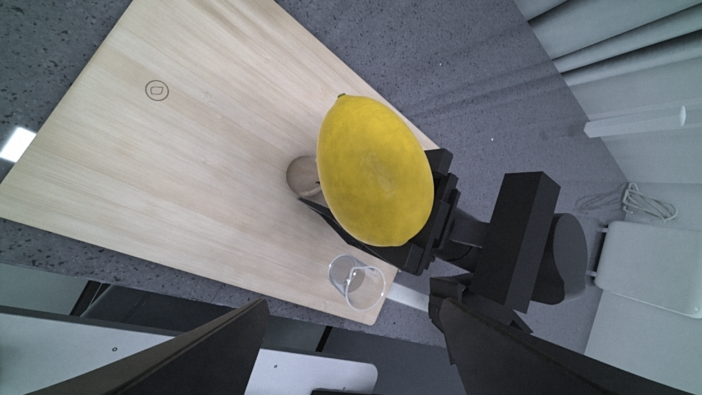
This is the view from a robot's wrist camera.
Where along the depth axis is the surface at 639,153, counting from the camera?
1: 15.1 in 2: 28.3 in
2: 28.3 in
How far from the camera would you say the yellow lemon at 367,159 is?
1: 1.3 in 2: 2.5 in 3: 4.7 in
3: 4.7 in
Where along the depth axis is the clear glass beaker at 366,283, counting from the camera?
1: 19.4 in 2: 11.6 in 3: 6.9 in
2: 11.6 in
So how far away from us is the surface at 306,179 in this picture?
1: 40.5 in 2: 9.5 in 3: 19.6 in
2: 9.5 in
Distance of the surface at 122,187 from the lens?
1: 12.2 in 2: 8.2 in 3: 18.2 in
2: 8.2 in
